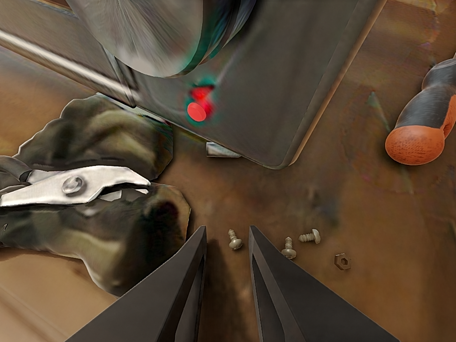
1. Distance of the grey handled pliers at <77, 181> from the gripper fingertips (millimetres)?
roughly 89 millimetres
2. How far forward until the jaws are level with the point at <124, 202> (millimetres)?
Estimated 6 millimetres.
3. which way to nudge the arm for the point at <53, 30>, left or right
Left.
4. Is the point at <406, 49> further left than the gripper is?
No.
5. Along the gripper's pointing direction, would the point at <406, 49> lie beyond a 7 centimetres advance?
Yes.
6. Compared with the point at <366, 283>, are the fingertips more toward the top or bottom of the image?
The fingertips are nearer the top of the image than the point at <366, 283>.
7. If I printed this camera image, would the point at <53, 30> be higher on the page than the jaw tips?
Yes.
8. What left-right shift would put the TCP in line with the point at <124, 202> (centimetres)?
Something like 6 centimetres to the left.
